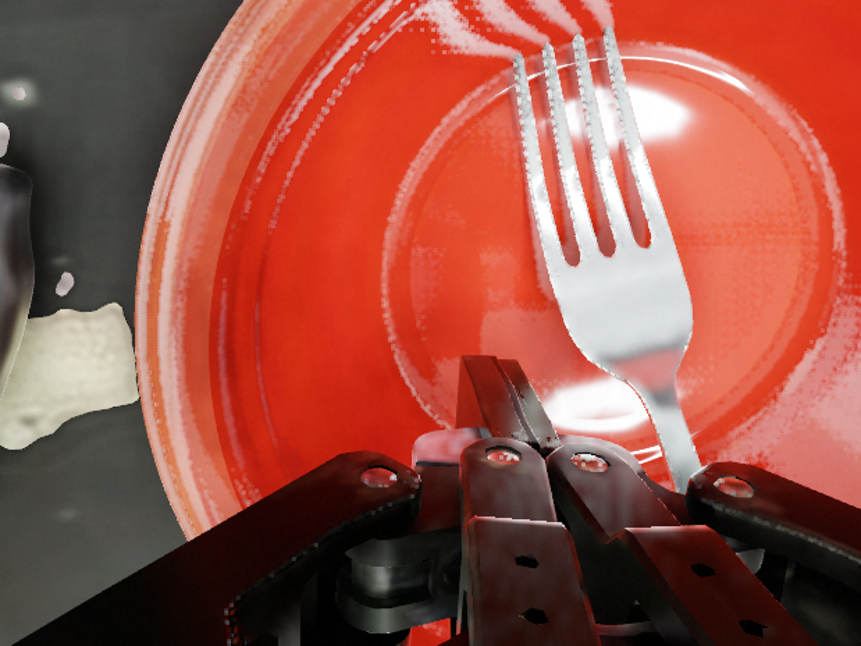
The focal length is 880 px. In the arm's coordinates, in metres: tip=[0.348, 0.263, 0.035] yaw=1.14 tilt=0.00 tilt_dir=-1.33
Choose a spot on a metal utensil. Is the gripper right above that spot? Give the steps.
Metal utensil: pixel (616, 323)
Where the gripper would land: (468, 359)
Gap right in the picture ≈ 0.025 m
Gap up in the picture ≈ 0.015 m
Picture right, in the arm's axes = (cos(yaw), sin(yaw)) = (cos(1.14), sin(1.14)) = (0.418, 0.909)
Picture up, in the arm's axes = (-sin(yaw), cos(yaw)) = (-0.909, 0.418)
Move = gap right * picture right + gap up * picture up = 0.025 * (0.418, 0.909) + 0.015 * (-0.909, 0.418) = (-0.003, 0.029) m
New position = tip + move = (0.348, 0.263) + (-0.003, 0.029) = (0.345, 0.292) m
Length of the move = sqrt((-0.003)^2 + 0.029^2) = 0.029 m
Lined up (within 0.02 m)? 0.029 >= 0.02, so no
